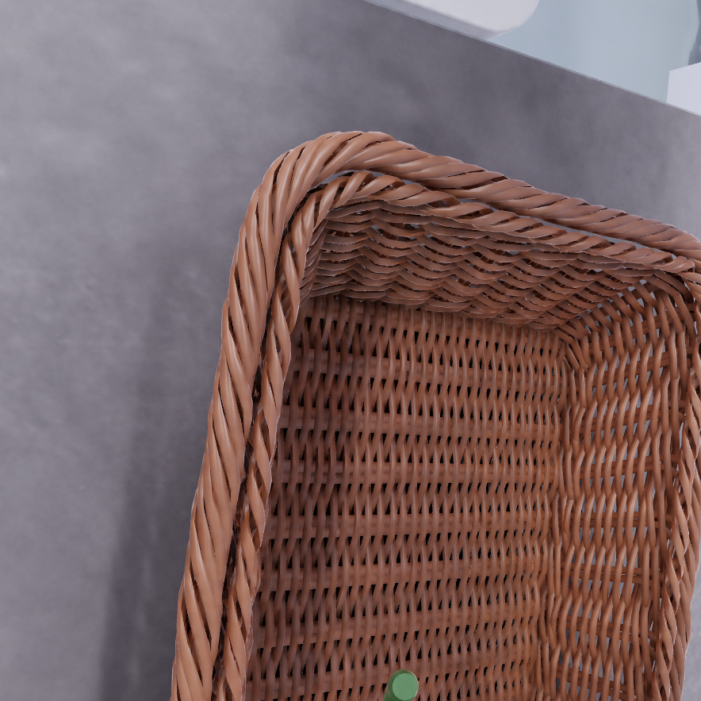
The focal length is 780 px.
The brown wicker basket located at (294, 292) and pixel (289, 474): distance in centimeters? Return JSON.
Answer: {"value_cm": 8.4}
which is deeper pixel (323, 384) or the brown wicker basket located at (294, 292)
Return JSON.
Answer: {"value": "pixel (323, 384)"}
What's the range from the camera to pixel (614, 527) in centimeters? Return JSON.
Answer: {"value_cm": 30.3}
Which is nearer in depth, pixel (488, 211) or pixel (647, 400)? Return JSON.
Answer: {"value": "pixel (488, 211)"}
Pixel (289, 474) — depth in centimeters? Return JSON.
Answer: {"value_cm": 25.6}
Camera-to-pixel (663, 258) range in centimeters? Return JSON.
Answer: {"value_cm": 26.9}
